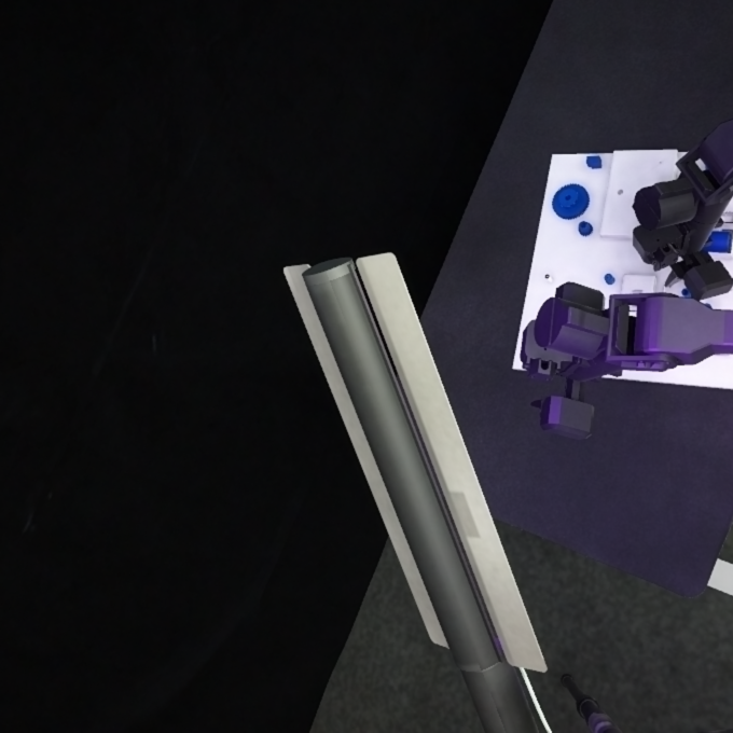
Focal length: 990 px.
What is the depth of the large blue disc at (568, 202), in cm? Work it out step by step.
Actual span ≈ 6.2 cm
Opposite edges: (557, 214), (584, 188)
Span in the image = √((584 - 557)² + (214 - 188)²) = 37 px
Distance = focal length · actual span / span in the image = 990 · 6.2 / 37 = 165.9 cm
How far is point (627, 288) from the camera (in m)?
1.545
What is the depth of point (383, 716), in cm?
240.0
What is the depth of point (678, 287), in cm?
150.9
